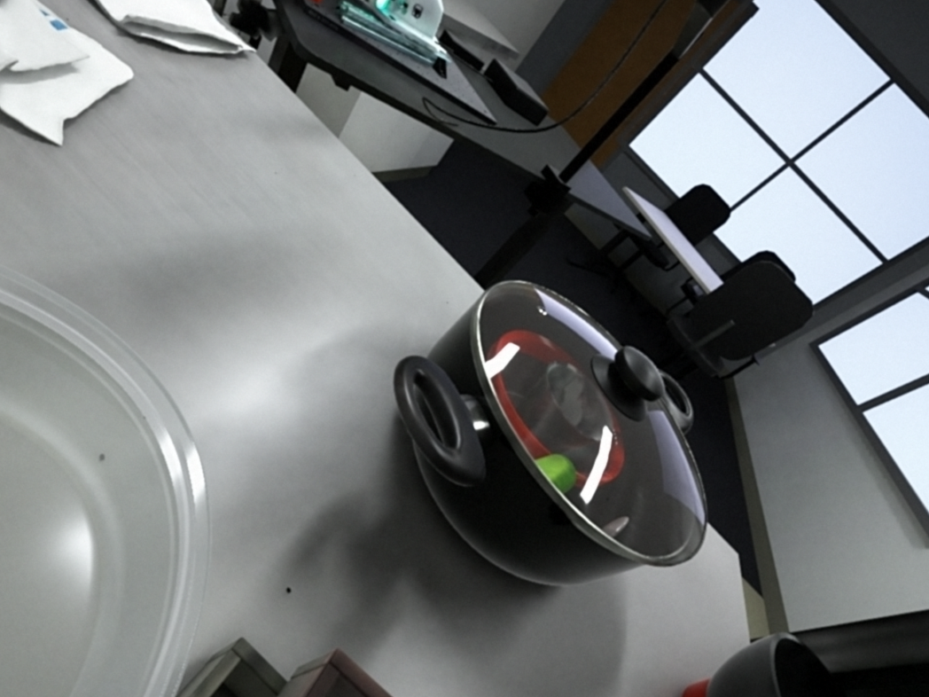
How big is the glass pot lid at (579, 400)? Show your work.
True span ≈ 24.0 cm
Edges: (500, 281), (686, 561)
Apparent span = sqrt((686 - 500)^2 + (561 - 281)^2) = 336 px
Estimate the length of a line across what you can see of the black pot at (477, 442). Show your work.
True span ≈ 19.5 cm
Edges: (435, 345), (569, 585)
Apparent span = sqrt((569 - 435)^2 + (585 - 345)^2) = 275 px
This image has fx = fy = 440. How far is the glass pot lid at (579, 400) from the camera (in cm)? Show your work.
Depth = focal length * true span / apparent span = 440 * 24.0 / 336 = 31.4 cm
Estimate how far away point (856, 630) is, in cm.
48.2
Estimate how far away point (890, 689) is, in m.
0.42
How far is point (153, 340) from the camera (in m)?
0.28
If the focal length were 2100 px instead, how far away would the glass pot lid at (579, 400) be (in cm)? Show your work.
Depth = focal length * true span / apparent span = 2100 * 24.0 / 336 = 150.0 cm
